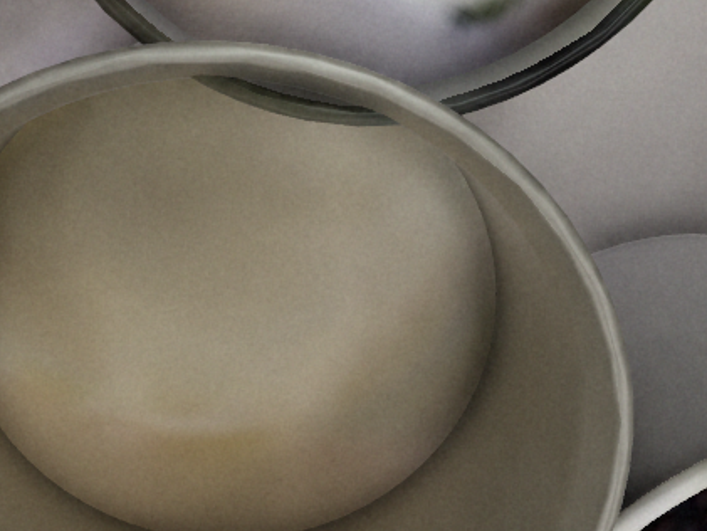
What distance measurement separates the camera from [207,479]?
10.27 inches

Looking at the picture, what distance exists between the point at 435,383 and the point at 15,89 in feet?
0.47

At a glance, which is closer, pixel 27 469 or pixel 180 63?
pixel 180 63

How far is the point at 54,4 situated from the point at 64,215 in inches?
2.38

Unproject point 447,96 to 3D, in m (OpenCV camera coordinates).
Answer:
(0.017, -0.030, 0.169)

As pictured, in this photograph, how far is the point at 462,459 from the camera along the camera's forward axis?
24.9 centimetres

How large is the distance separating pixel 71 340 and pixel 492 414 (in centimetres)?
10.8

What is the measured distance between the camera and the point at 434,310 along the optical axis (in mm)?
248

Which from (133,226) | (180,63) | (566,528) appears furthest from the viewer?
(133,226)

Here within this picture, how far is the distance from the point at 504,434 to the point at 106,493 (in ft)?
0.35

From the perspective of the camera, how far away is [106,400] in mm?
250

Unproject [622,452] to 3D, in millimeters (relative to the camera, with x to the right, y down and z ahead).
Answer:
(50, 35, 186)

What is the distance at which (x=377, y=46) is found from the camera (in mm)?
172

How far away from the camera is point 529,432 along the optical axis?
0.22 metres

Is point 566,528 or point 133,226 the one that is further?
point 133,226

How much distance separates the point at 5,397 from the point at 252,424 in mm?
65

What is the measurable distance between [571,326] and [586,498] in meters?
0.04

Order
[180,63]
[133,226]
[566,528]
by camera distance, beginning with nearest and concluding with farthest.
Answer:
[180,63], [566,528], [133,226]

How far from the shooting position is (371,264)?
24.2cm

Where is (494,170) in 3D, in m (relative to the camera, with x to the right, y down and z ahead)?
(0.024, -0.016, 0.164)

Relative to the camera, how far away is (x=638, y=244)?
281 millimetres

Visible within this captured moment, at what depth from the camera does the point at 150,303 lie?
24.0 centimetres

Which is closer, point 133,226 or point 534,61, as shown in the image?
point 534,61
